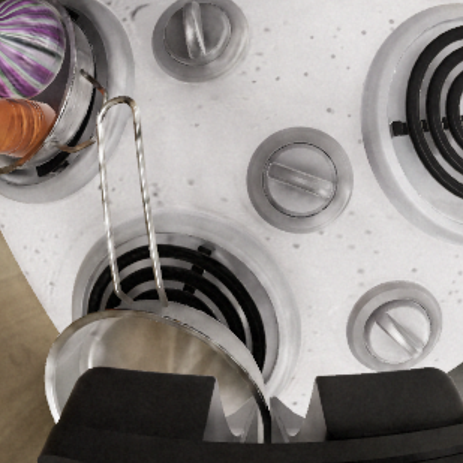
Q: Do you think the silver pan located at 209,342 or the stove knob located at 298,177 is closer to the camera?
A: Closer: the silver pan
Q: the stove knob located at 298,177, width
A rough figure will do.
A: About 3 cm, judging by the image.
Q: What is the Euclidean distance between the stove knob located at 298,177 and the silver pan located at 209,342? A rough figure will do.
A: It comes to 8 cm.
